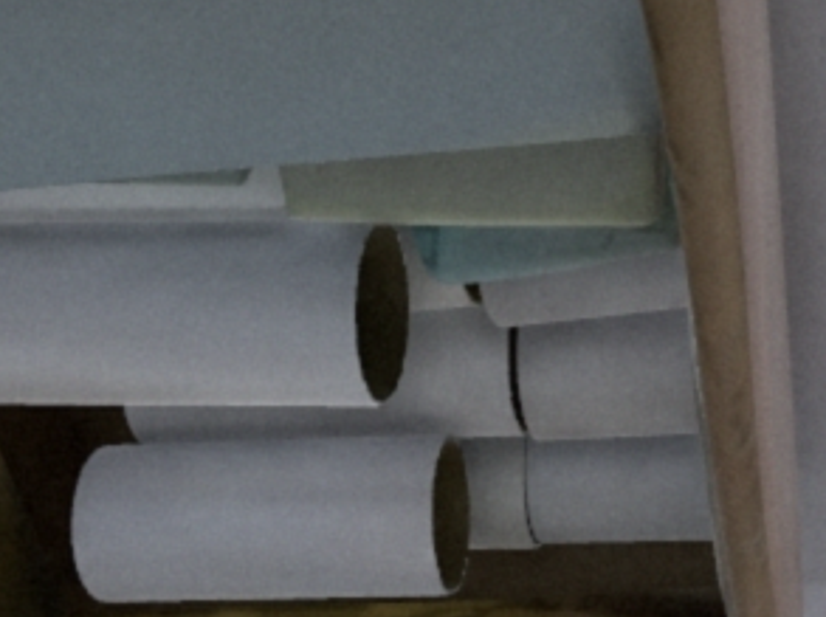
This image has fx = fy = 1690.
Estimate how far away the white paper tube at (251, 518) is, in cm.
46.1
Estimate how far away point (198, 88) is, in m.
0.30
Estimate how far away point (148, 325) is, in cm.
39.5
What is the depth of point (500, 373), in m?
0.45
